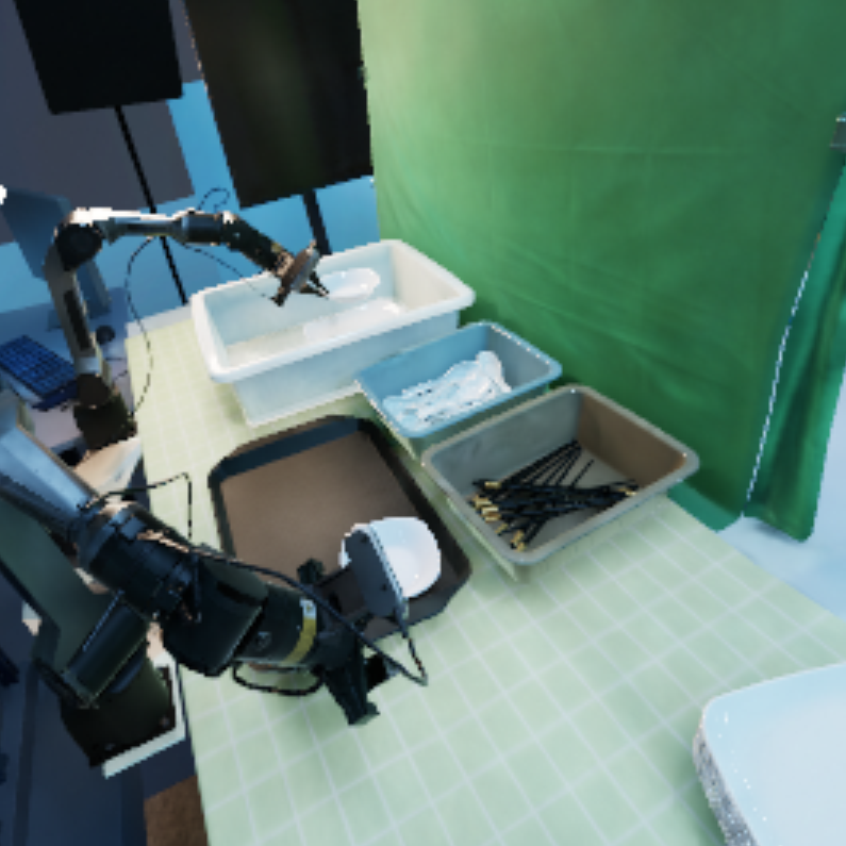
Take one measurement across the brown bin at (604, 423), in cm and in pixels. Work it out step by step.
True span ≈ 22.0 cm
Edge pixels: (525, 402), (604, 538)
Span in the image = √((604 - 525)² + (538 - 402)²) = 157 px
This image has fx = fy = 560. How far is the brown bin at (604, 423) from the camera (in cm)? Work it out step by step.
Depth = focal length × true span / span in the image = 560 × 22.0 / 157 = 78.5 cm
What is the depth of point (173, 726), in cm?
62.2
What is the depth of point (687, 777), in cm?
51.7
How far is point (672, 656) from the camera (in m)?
0.61
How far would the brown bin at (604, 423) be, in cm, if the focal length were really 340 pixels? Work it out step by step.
Depth = focal length × true span / span in the image = 340 × 22.0 / 157 = 47.6 cm
